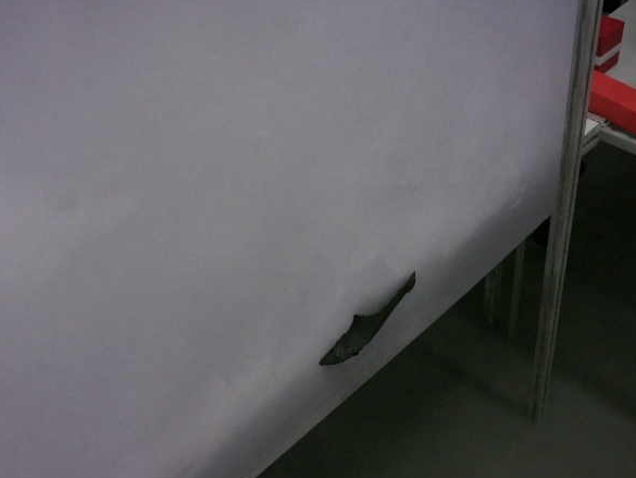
distance camera the black cloth garment at (371, 322)
Answer in m.
Answer:
The black cloth garment at (371, 322) sits about 1.17 m away.
Can you tell how far the surface at (620, 205) is from the camera, in m?
Answer:
The surface at (620, 205) sits about 2.49 m away.
Report the depth value at the surface at (458, 334). Answer in m.
Answer:
Maybe 2.17 m.
Report the depth value at the surface at (440, 474). Answer in m.
Answer:
Close to 1.87 m.
In this picture, how far from the camera is the surface at (530, 297), in m?
Answer:
2.24 m from the camera.
what depth is the surface at (581, 311) at
Answer in m.
Answer:
The surface at (581, 311) sits about 2.19 m away.
